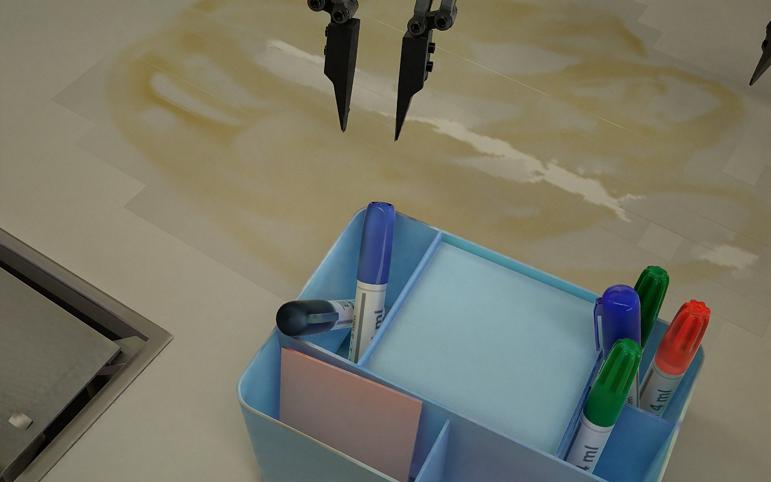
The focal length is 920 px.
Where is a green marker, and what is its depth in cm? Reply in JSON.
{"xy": [593, 440], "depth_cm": 44.6}
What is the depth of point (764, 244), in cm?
62.3
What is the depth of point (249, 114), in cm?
69.4
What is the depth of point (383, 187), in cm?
65.2
